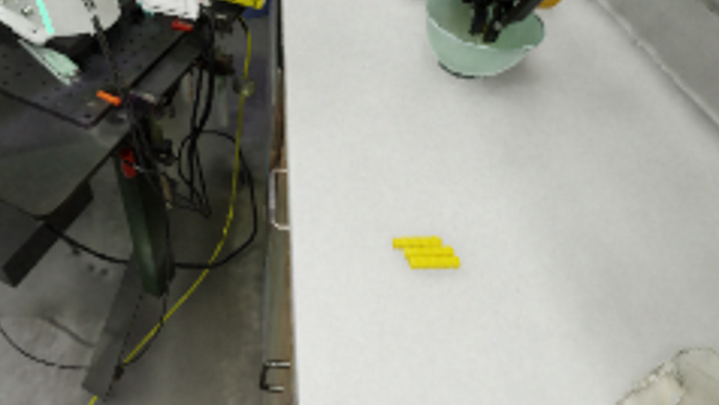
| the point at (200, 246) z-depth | 145.2cm |
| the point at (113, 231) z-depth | 139.7cm |
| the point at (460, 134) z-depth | 68.4cm |
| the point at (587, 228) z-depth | 63.2cm |
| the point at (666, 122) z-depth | 79.0cm |
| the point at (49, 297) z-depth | 123.6cm |
